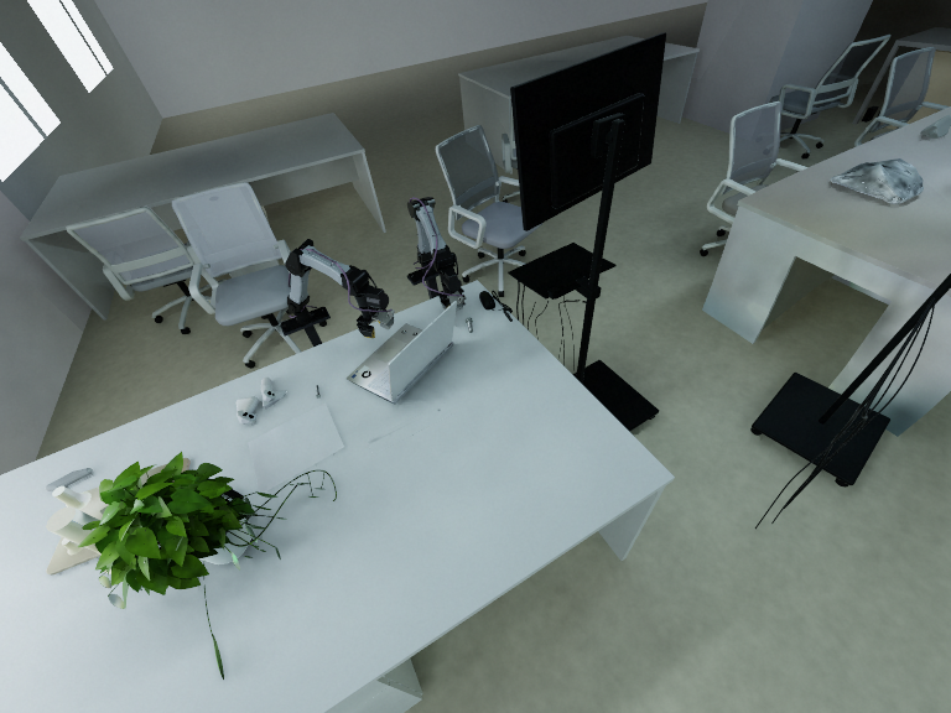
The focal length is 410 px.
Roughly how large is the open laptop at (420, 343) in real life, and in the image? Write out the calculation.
Actual size ≈ 44.2 cm
Opposite edges: (369, 392), (455, 311)
Size in pixels = sqrt((455 - 369)^2 + (392 - 311)^2) = 118 px
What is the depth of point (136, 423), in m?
1.540
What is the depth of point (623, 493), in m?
1.196
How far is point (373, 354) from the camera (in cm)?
166.3
